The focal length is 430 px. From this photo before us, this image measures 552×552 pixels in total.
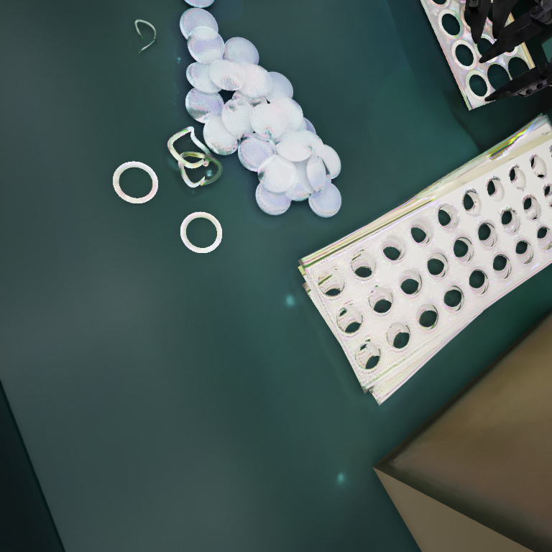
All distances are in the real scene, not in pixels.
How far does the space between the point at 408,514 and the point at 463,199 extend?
0.289 m

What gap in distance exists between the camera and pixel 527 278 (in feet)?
1.456

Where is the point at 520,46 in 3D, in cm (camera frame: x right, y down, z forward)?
(27.6, -25.9, 49.0)

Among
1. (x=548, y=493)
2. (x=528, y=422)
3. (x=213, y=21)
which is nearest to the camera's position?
(x=548, y=493)

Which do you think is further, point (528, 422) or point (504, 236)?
point (504, 236)

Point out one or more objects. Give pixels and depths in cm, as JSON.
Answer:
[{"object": "white perforated sheet", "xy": [349, 295], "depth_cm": 37.2}, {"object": "white holed sheet", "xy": [437, 11], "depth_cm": 45.4}]

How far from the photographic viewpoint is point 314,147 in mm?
374

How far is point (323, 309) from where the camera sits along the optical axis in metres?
0.366

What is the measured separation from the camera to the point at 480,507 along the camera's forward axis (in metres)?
0.266

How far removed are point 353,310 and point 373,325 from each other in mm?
21

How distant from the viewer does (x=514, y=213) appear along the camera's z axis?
44.8 cm

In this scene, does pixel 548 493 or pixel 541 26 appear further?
pixel 541 26

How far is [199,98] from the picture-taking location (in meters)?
0.353

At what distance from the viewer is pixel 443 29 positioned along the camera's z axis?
0.453 m

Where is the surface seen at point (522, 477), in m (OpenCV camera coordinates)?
(0.153, 0.125, 0.270)

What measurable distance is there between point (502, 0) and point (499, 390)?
40.0cm

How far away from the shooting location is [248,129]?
0.362 m

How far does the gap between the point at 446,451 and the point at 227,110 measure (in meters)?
0.319
